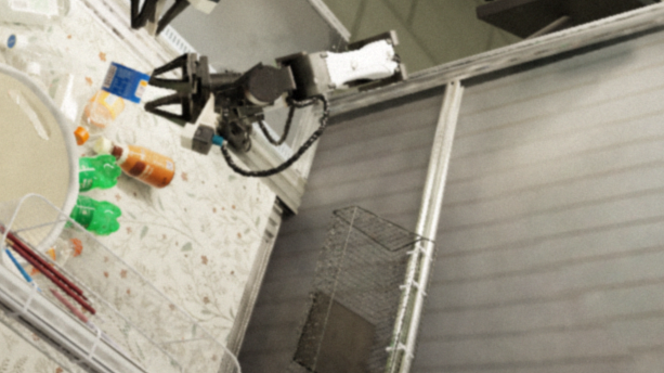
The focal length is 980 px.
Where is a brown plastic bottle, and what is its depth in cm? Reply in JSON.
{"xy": [158, 170], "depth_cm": 178.8}
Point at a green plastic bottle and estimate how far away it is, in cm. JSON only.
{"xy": [105, 176], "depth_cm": 169.3}
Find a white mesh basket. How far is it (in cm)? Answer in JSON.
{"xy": [13, 231], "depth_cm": 117.7}
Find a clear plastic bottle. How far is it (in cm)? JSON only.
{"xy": [51, 9], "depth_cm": 171.3}
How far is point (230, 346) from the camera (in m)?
1.908
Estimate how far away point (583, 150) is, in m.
1.741
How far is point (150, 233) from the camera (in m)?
1.813
